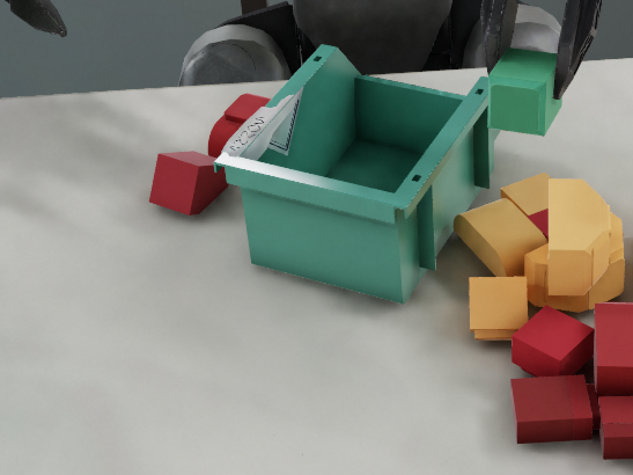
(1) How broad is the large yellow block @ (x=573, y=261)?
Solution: 1.3 inches
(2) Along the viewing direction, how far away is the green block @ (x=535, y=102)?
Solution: 31.4 inches
